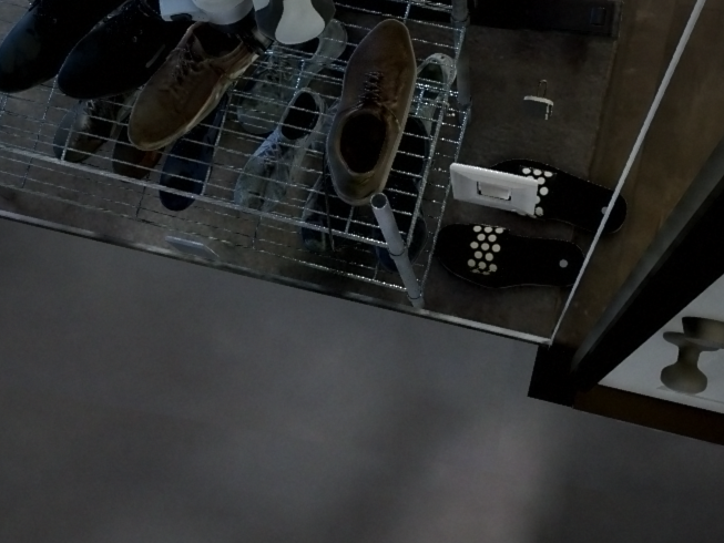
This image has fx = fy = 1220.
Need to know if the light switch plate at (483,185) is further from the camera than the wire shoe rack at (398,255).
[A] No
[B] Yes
A
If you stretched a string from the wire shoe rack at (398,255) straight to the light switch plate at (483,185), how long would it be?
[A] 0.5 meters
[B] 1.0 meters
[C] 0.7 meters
C
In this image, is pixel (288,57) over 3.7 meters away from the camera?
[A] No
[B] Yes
A
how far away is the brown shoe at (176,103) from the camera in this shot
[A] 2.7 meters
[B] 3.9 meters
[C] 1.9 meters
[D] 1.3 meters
C
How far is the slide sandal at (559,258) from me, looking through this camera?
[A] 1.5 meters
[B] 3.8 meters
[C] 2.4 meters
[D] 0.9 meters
C
